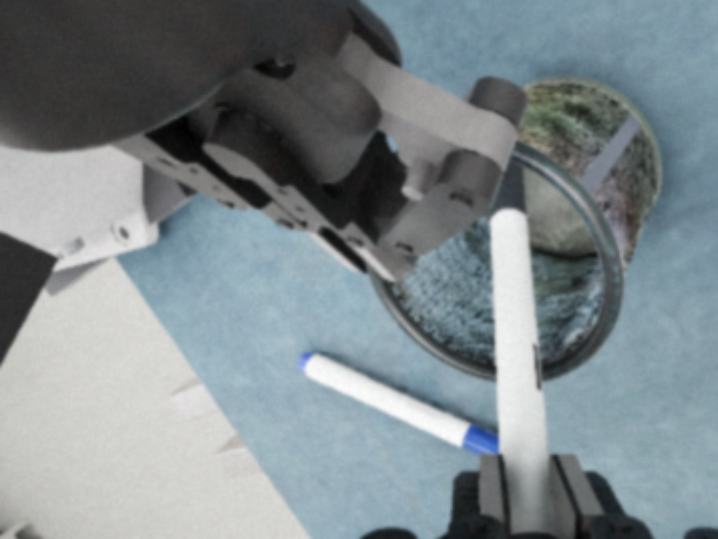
(1) which of the black capped white marker at [529, 439] and the surface at [624, 314] does the camera see from farther away
(A) the black capped white marker at [529, 439]
(B) the surface at [624, 314]
Solution: (B)
(2) Is the blue capped white marker at [330, 373] located more distant from the camera compared to the surface at [296, 125]?
(A) No
(B) Yes
Solution: (B)
(3) What's the distance to the surface at [250, 226] from the camera position?
(A) 39.5 cm
(B) 23.3 cm
Solution: (A)
(4) How far is the surface at [509, 180] from where the picture was taken?
(A) 80.3 cm
(B) 12.4 cm
(C) 43.0 cm
(D) 23.1 cm
Solution: (D)
(5) Checking: how far is the black capped white marker at [529, 439] from the surface at [624, 314]?
(A) 6.8 cm
(B) 58.7 cm
(C) 14.0 cm
(D) 28.7 cm
Solution: (C)
(6) Which is nearer to the camera, would you say: the surface at [17, 133] or the surface at [606, 240]?
(A) the surface at [606, 240]
(B) the surface at [17, 133]
Solution: (B)
(7) What's the distance between the blue capped white marker at [330, 373] and the surface at [250, 226]?
(A) 10.2 cm
(B) 5.2 cm
(C) 20.3 cm
(D) 40.2 cm
Solution: (A)
